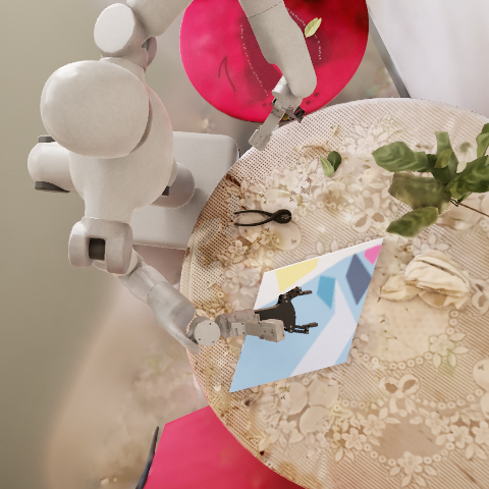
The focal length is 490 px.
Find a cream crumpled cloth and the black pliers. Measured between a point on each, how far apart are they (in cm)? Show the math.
Cream crumpled cloth: at (422, 280), depth ≈ 129.1 cm
Black pliers: at (280, 219), depth ≈ 138.2 cm
Difference across the image ≈ 39.0 cm
Depth difference = 138.2 - 129.1 = 9.1 cm
Distance = √(difference across the image² + depth difference²) = √(39.0² + 9.1²) = 40.0 cm
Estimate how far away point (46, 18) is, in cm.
238.0
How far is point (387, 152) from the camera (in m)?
1.218
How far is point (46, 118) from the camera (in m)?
0.759
